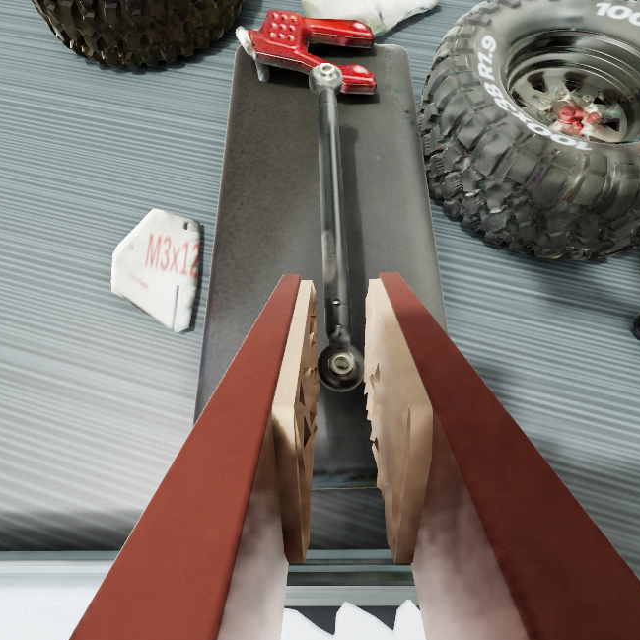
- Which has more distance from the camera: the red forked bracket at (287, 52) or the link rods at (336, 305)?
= red forked bracket
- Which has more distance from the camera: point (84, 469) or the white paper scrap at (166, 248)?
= white paper scrap at (166, 248)
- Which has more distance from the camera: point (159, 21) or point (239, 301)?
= point (159, 21)
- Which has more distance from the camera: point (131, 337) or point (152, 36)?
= point (152, 36)
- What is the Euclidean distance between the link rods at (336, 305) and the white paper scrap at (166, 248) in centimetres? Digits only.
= 8.7
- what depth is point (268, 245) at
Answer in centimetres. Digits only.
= 11.5
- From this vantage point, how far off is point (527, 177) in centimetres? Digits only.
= 10.5
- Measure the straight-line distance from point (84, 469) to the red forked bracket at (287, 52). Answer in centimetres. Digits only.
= 15.4
